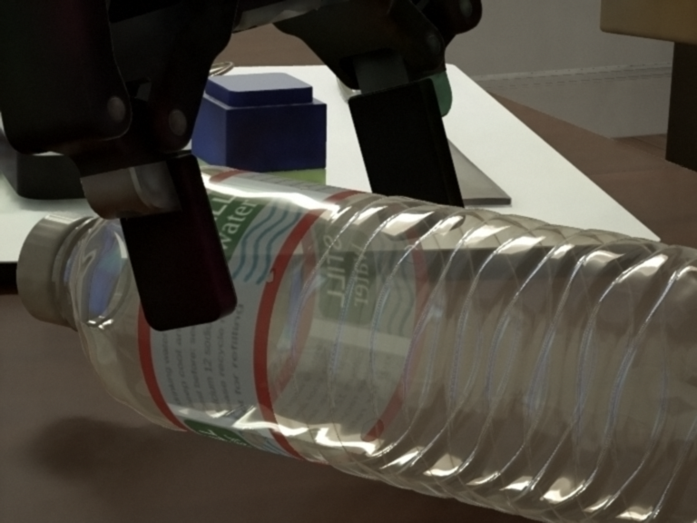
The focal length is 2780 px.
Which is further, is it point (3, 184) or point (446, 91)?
point (3, 184)

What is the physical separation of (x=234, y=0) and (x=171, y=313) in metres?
0.071

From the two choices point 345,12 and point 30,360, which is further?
point 30,360

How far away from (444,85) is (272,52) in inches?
19.15

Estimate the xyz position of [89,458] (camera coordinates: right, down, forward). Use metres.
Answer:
(-0.060, 0.046, 0.644)

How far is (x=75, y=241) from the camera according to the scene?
669 mm

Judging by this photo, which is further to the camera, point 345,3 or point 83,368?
point 83,368

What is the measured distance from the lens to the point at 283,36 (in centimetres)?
120.9

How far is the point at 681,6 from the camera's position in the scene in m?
1.246

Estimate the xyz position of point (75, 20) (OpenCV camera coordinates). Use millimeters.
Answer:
(-57, -50, 581)

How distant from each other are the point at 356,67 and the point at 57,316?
96mm

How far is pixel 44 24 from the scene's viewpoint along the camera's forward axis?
0.585 meters

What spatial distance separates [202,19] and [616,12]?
2.235ft

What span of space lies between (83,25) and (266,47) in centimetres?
60.1

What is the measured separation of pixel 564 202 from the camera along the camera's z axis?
34.35 inches

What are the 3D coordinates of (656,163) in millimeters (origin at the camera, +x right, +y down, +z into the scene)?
(107, -34, 967)

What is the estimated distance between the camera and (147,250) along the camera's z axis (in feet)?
2.018

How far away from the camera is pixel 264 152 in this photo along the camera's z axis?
0.816 m

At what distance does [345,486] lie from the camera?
628mm

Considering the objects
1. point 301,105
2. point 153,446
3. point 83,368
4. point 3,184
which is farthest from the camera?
point 3,184

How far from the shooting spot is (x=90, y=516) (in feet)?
1.987

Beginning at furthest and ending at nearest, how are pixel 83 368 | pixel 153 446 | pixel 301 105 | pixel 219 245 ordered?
pixel 301 105 → pixel 83 368 → pixel 153 446 → pixel 219 245

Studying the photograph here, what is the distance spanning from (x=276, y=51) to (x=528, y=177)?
287 millimetres
